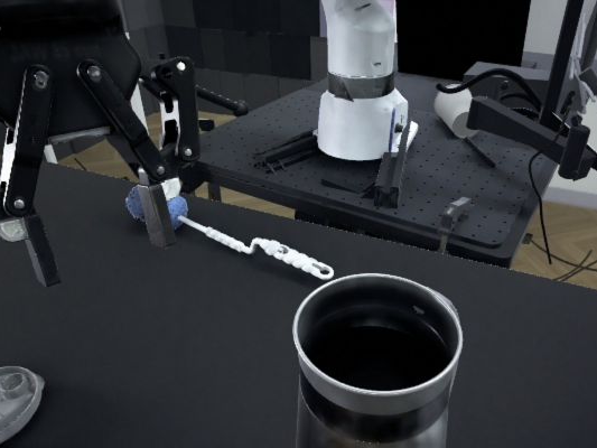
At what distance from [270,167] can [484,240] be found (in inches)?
15.14

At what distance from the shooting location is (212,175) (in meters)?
0.93

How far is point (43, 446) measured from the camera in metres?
0.46

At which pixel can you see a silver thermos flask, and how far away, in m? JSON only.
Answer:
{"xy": [360, 347], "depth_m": 0.307}

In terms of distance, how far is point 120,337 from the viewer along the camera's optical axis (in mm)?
566

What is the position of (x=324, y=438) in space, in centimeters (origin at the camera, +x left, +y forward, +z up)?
(-1.3, 24.3, -10.5)

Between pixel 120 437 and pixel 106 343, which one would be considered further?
pixel 106 343

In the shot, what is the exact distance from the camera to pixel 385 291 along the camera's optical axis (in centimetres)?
27.9

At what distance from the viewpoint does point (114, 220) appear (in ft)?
2.57

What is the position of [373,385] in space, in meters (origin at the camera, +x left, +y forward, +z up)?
(-0.050, 0.329, -0.108)

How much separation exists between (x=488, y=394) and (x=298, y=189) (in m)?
0.46

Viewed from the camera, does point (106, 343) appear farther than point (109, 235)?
No

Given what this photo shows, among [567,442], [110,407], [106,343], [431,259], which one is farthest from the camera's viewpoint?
[431,259]

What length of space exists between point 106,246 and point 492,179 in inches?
25.03

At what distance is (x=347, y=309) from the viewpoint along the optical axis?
285 mm

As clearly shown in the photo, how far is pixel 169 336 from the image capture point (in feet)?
1.85

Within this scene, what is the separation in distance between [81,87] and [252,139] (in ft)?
2.54

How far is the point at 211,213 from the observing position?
790 mm

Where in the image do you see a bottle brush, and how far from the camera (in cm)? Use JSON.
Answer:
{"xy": [177, 220], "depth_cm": 73.0}
